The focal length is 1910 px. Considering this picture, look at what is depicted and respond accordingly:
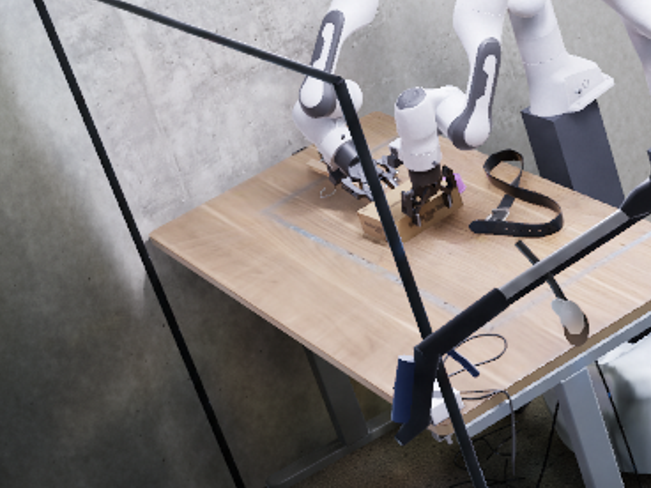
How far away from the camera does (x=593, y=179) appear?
487.4cm

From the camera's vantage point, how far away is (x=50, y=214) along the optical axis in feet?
15.64

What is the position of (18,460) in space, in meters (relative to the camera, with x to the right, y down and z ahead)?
(-0.786, 0.555, 4.900)

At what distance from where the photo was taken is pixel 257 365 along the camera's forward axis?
5.23 m

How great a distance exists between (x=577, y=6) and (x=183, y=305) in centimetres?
141.6

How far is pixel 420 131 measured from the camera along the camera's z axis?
4249mm

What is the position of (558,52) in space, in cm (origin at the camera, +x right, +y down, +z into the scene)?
(57.6, -47.5, 473.9)

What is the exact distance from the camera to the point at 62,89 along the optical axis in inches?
186.74

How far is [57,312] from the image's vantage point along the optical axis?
15.900 feet

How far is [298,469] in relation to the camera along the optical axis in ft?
17.40

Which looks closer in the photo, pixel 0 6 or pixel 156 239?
pixel 0 6

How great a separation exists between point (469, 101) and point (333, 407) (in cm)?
135.4

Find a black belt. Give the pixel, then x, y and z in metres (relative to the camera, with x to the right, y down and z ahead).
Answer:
[487, 227], at (0.367, -0.038, 4.341)

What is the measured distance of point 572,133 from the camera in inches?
189.10

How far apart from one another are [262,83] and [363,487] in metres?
1.12

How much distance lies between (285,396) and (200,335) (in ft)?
1.11

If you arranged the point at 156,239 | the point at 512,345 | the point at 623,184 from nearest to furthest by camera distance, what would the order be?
the point at 512,345 → the point at 156,239 → the point at 623,184

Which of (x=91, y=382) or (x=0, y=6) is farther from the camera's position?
(x=91, y=382)
